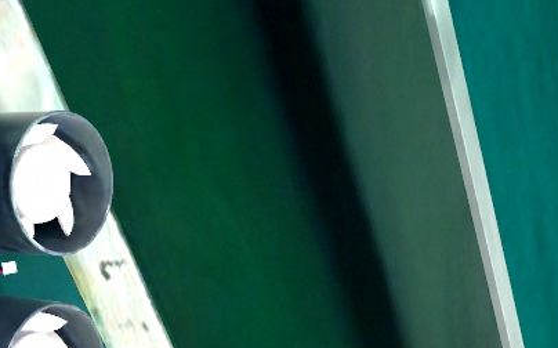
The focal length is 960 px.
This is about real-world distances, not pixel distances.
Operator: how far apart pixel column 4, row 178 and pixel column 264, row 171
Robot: 27.0 cm
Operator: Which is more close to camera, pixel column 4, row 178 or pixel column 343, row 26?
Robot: pixel column 4, row 178
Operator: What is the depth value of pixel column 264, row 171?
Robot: 58.2 cm
